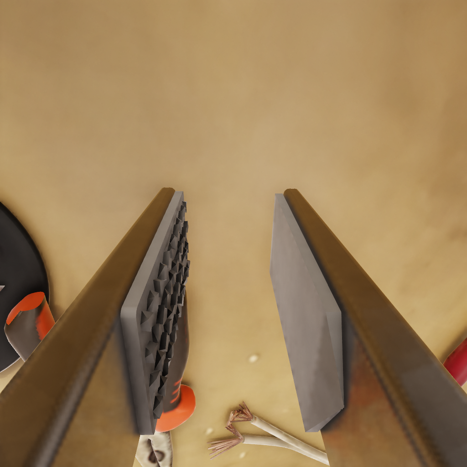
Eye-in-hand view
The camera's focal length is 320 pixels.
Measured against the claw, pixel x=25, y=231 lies left.
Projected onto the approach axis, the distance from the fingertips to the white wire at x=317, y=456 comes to 5 cm.
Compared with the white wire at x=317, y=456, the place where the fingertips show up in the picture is higher.
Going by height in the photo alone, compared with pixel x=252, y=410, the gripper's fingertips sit higher.
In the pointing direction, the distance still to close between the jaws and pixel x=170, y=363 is 2 cm.
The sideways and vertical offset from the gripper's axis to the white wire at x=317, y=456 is 6 cm to the right and 20 cm down.
